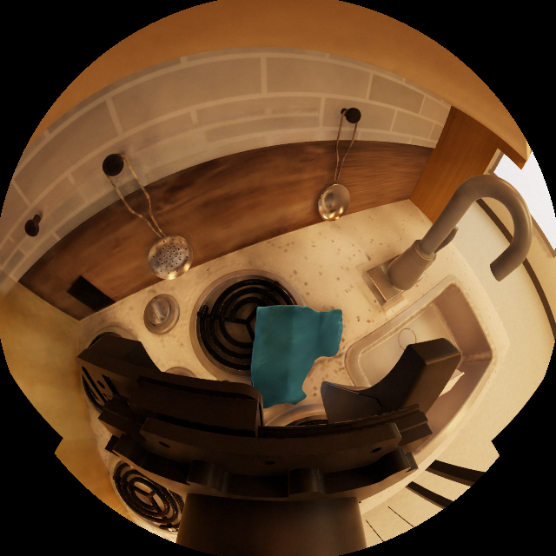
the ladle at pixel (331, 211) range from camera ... 25 cm
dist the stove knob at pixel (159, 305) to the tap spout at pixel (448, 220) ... 32 cm
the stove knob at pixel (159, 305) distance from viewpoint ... 21 cm
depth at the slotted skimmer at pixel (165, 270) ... 20 cm
